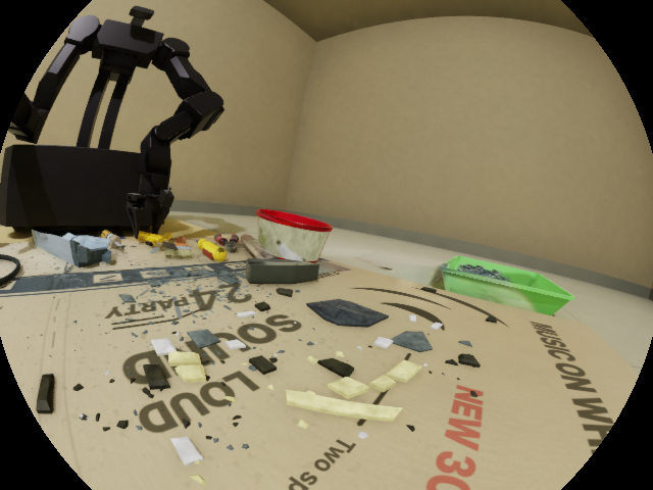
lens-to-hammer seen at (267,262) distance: 33.7 centimetres
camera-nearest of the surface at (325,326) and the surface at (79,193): The surface at (325,326)
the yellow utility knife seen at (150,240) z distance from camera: 41.2 centimetres
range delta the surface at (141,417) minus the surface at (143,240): -35.7 centimetres
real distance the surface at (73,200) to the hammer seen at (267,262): 58.7 centimetres
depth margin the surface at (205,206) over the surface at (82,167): 163.8 centimetres
